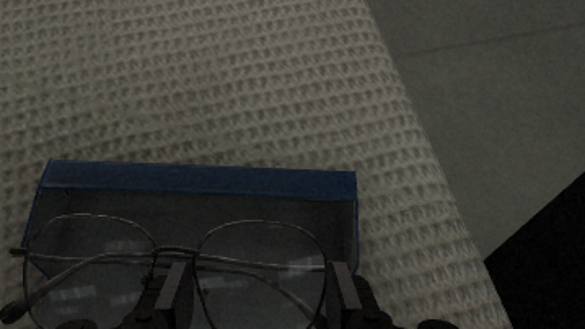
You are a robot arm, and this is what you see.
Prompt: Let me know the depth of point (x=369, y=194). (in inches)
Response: 11.8

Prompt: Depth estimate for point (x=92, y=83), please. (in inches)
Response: 12.8

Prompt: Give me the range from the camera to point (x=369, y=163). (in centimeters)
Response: 31.2

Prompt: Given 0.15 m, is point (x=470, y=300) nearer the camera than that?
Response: no

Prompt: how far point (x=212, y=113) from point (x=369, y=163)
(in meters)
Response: 0.101

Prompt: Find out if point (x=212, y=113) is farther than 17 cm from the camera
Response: yes

